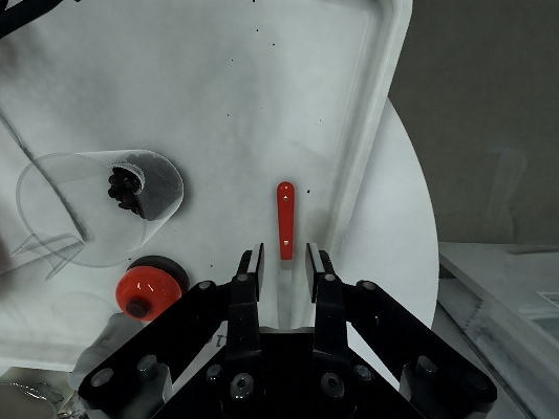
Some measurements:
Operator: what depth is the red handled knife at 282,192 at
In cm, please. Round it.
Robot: 22 cm
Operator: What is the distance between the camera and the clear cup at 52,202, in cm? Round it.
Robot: 17 cm
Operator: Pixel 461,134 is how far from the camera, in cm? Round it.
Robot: 90 cm
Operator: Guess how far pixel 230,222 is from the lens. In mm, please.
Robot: 245 mm
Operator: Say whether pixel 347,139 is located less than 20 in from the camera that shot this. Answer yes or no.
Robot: yes
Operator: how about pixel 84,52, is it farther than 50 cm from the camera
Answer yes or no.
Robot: no
